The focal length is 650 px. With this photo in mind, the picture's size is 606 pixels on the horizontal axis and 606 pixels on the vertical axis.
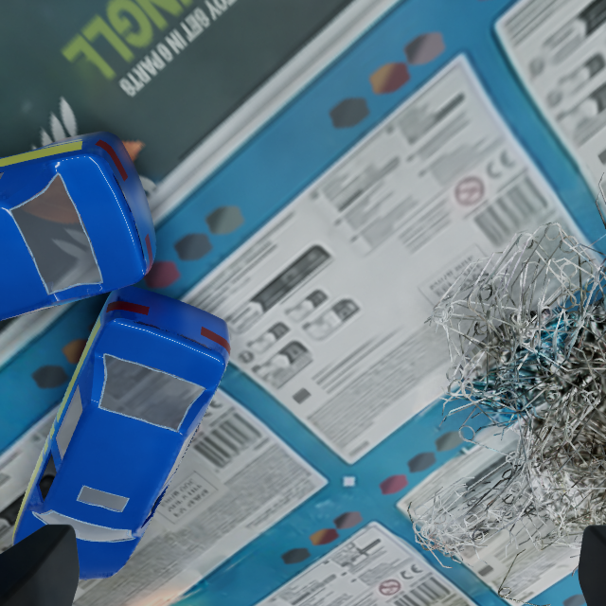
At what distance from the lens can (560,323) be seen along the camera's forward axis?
0.858 ft

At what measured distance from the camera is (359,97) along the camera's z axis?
21.1 centimetres

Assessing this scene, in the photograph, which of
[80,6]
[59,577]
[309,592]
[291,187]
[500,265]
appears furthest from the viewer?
[309,592]

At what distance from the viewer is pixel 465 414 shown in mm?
280

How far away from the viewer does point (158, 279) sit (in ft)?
0.76

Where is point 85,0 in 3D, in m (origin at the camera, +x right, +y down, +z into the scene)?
(-0.065, -0.090, 0.195)

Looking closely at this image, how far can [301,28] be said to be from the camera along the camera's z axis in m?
0.20

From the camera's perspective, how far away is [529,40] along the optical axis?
21.3 cm

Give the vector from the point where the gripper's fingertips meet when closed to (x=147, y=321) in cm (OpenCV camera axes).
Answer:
(-5.5, -3.3, 11.3)

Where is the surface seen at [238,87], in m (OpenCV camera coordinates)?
(-0.021, -0.069, 0.208)

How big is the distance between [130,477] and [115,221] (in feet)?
0.29

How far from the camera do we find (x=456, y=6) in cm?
20.1

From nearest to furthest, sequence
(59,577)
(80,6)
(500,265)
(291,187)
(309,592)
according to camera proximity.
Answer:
(59,577) < (80,6) < (291,187) < (500,265) < (309,592)

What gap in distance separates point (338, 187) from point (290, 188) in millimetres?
17

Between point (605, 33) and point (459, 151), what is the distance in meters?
0.06

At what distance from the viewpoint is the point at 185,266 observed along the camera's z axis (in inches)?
9.07

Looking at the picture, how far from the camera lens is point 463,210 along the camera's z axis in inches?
9.44

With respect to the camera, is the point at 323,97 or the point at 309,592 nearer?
the point at 323,97

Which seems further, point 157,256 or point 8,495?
point 8,495

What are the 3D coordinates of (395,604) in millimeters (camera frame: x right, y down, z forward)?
(47, 152, 329)

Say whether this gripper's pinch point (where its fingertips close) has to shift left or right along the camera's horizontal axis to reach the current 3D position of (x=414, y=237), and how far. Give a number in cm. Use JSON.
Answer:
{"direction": "right", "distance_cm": 3.7}

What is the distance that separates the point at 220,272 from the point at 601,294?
0.503 feet

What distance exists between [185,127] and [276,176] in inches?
1.32

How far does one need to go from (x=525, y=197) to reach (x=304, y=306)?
9.1cm

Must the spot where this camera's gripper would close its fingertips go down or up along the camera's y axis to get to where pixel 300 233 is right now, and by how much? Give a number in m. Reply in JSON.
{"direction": "up", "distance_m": 0.064}

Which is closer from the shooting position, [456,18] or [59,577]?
[59,577]

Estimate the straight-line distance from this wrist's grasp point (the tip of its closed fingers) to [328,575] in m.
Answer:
0.23
